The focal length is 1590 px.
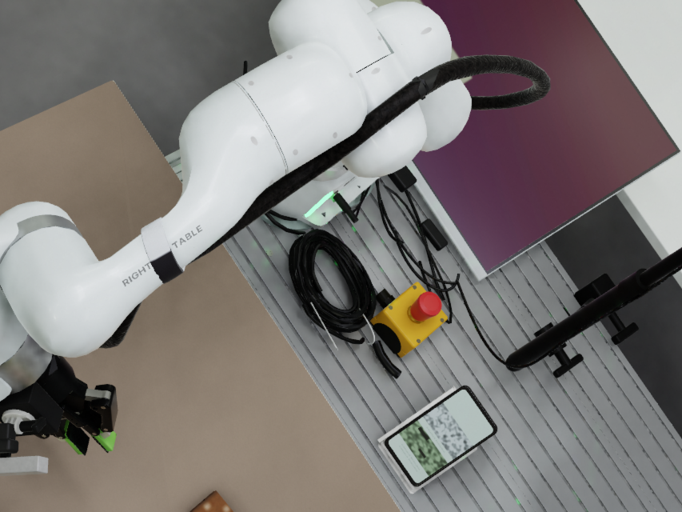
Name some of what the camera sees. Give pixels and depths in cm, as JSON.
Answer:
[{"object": "emergency stop button", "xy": [394, 321], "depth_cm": 226.5}, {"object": "coiled cables", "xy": [355, 303], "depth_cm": 227.4}, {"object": "phone stand", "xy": [406, 481], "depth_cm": 223.3}]

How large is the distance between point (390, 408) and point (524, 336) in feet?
0.872

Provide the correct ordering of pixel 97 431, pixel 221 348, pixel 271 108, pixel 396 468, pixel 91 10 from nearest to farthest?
pixel 271 108, pixel 97 431, pixel 221 348, pixel 396 468, pixel 91 10

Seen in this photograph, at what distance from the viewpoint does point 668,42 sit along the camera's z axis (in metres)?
2.819

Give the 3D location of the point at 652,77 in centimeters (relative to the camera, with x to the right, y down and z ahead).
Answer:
(54.2, -31.1, 277.0)

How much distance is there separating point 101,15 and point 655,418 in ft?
4.747

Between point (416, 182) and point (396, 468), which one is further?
point (416, 182)

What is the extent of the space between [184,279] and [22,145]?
27.1 centimetres

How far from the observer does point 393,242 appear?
2379 millimetres

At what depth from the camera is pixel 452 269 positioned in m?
2.404

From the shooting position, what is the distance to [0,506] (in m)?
1.849

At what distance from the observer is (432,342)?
92.23 inches

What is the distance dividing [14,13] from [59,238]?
171.5 centimetres

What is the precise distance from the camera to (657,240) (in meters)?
2.638

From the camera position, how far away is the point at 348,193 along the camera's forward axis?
2350mm

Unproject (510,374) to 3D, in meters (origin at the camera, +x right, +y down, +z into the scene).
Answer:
(0.253, 0.178, 2.376)

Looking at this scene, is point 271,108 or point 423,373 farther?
point 423,373

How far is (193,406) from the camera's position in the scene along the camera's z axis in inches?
78.74
